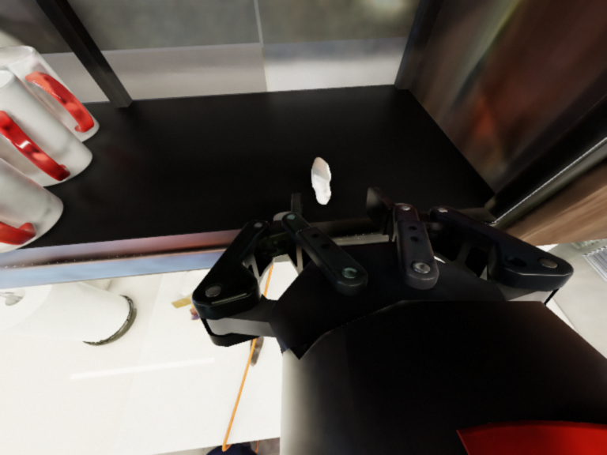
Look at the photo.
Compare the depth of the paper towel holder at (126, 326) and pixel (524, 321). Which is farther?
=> I think the paper towel holder at (126, 326).
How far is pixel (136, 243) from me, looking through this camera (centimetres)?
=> Depth: 21.5 cm.
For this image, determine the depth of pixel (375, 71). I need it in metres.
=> Looks like 0.389 m.
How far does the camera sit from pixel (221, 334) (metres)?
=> 0.079 m or so.
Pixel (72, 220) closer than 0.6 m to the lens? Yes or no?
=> Yes.
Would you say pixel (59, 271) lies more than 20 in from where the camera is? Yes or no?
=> No.
